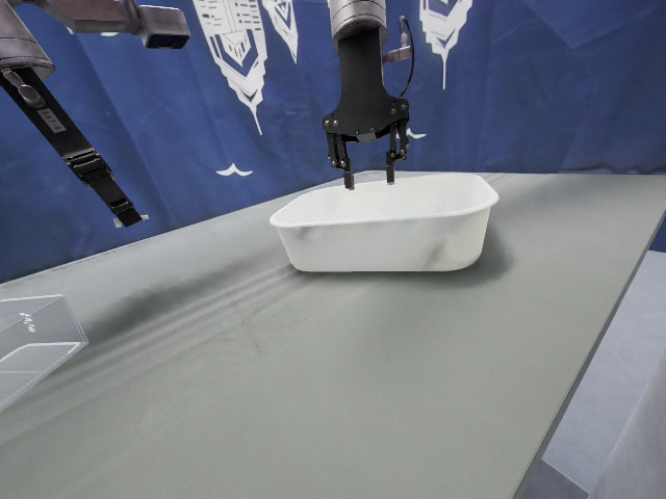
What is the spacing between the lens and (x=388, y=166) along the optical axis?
259mm

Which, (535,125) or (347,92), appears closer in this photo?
(347,92)

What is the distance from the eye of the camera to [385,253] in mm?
249

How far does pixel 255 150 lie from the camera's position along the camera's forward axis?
65.2 centimetres

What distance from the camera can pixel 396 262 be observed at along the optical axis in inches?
9.89

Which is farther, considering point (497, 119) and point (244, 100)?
point (244, 100)

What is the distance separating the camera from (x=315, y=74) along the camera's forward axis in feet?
2.167

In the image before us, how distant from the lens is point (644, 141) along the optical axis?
36.5cm

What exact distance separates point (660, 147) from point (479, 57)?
321 mm

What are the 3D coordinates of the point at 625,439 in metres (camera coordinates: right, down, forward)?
(0.154, 0.100, 0.132)

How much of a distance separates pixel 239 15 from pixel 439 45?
43.1cm

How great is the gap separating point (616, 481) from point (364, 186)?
34.0 centimetres

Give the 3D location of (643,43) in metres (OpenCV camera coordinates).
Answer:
(0.415, -0.276, 0.336)

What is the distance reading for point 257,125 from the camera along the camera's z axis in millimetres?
634

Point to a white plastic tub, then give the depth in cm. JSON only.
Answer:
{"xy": [394, 224], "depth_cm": 23.0}

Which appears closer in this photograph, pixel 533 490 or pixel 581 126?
pixel 581 126

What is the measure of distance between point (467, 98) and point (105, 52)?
70.9 cm

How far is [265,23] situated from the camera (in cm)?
55.5
